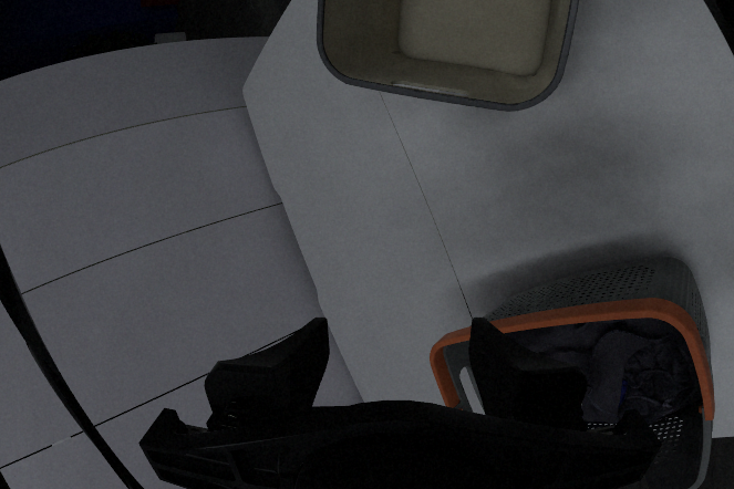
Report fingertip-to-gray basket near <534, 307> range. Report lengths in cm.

32.2 centimetres

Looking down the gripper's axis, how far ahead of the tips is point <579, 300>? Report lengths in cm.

20.1 centimetres

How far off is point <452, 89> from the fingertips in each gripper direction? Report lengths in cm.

Right: 5.6 centimetres / up: 15.0 centimetres / forward: 24.2 centimetres

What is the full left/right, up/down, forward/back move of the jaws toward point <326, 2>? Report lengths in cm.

Left: 7.8 centimetres / up: 24.9 centimetres / forward: 23.0 centimetres

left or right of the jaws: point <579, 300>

Right

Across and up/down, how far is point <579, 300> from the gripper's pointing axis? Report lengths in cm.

Right: 21.0 centimetres / down: 7.8 centimetres

